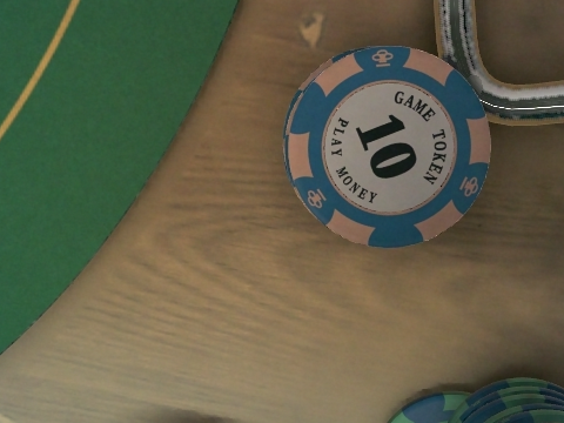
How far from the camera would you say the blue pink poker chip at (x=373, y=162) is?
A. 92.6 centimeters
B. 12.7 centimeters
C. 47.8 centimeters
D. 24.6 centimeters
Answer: B.
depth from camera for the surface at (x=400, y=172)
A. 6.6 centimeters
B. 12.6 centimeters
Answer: B.
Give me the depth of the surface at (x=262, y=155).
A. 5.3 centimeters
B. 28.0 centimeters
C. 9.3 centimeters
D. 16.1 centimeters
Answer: D.
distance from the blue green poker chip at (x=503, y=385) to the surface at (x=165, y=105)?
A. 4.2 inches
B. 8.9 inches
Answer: A.
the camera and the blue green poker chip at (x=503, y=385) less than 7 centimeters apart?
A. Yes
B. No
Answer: B.
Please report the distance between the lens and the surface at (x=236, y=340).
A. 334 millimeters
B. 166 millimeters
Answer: B.
